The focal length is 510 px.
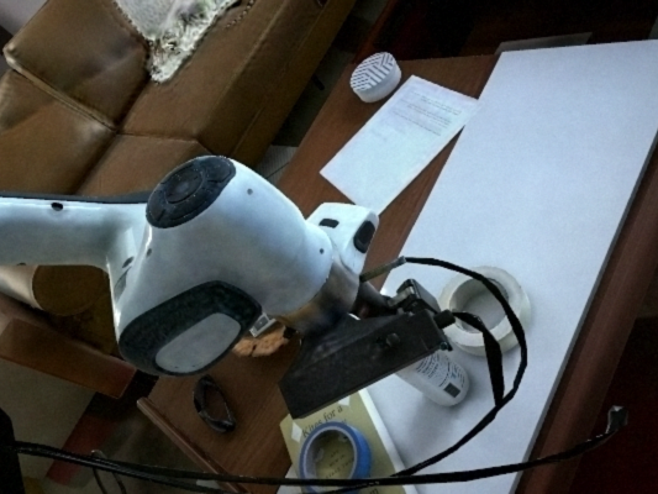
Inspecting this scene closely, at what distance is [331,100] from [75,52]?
3.601 feet

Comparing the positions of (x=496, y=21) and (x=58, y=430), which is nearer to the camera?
(x=496, y=21)

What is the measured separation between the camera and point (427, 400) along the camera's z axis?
69.2 centimetres

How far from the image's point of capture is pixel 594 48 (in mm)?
826

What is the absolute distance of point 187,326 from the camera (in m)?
0.36

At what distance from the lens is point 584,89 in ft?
2.62

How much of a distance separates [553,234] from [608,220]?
6.8 centimetres

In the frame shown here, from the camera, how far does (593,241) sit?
674 millimetres

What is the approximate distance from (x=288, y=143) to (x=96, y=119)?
687 millimetres

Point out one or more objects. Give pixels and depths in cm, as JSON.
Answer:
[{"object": "blue tape roll", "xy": [353, 435], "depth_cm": 66.2}, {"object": "white paper sheet", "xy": [421, 113], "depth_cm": 98.7}, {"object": "sunglasses", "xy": [200, 404], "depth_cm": 91.4}, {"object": "white round container", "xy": [396, 78], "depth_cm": 106.6}]

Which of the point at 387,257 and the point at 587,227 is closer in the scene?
the point at 587,227

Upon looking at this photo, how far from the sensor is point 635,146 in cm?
70.6

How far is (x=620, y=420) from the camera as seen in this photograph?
34.7cm

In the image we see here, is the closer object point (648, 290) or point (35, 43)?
point (648, 290)

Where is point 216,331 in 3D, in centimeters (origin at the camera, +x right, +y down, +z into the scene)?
(-8.4, 6.3, 38.0)

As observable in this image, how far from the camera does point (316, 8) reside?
1725 mm

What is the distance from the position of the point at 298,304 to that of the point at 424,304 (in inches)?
5.95

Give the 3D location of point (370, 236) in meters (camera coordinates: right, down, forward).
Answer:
(0.038, -0.010, 0.469)
